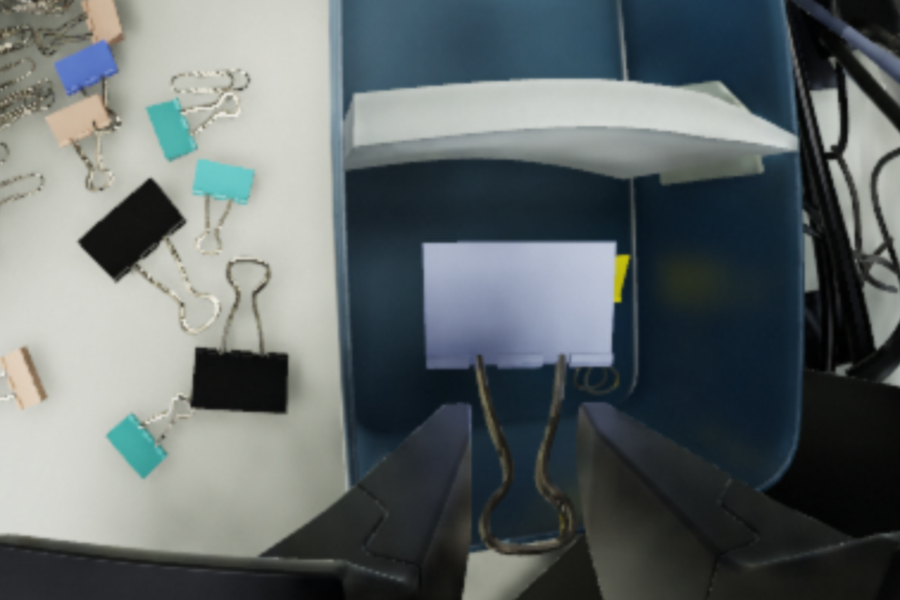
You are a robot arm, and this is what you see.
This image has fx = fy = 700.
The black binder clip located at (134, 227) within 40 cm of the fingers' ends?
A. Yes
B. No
A
